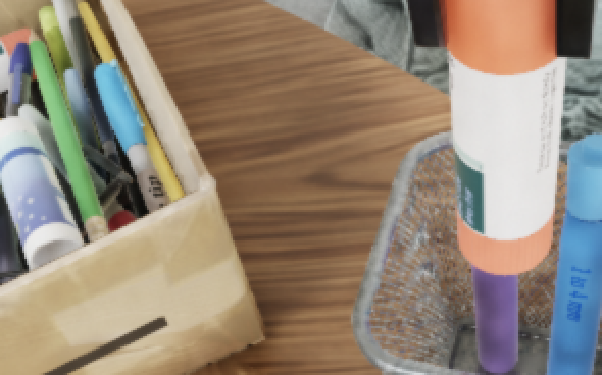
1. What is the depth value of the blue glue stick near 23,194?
0.393 meters, roughly.
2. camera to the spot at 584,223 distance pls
Its depth is about 0.320 meters.
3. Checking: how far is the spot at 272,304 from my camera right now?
Estimated at 0.436 meters.
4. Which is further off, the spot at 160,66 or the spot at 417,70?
Looks like the spot at 417,70.
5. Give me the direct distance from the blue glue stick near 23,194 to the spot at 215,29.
I get 0.212 meters.
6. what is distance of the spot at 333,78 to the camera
The camera is 0.526 meters from the spot at 333,78.
